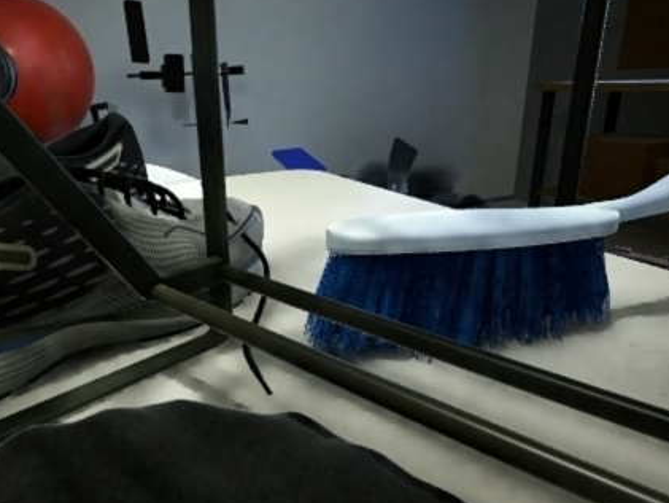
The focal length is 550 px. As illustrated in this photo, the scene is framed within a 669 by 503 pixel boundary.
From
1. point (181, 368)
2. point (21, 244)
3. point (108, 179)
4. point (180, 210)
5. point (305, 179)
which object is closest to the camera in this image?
point (21, 244)

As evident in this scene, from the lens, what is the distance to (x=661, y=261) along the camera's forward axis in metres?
0.66

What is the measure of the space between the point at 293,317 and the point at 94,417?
16.8cm

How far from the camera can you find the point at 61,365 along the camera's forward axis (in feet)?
0.87

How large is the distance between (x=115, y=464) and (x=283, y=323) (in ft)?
0.57

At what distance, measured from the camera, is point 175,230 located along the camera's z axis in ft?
1.02

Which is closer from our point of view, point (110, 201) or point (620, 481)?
point (620, 481)

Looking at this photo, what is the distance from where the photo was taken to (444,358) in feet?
0.67

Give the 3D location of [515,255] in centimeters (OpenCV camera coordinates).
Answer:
(9.0, 0.3, 29.8)

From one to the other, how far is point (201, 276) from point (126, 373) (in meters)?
0.06

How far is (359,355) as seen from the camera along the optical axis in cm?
28.8

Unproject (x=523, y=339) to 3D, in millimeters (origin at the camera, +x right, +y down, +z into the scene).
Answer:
(99, 48, 312)

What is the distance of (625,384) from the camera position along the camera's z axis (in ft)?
0.89

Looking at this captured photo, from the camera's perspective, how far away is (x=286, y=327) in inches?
12.53

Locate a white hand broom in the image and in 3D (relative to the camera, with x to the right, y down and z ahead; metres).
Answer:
(501, 288), at (0.082, 0.019, 0.292)

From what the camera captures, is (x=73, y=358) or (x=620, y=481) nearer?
(x=620, y=481)

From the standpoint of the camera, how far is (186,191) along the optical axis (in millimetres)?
653

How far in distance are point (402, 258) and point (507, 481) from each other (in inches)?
4.49
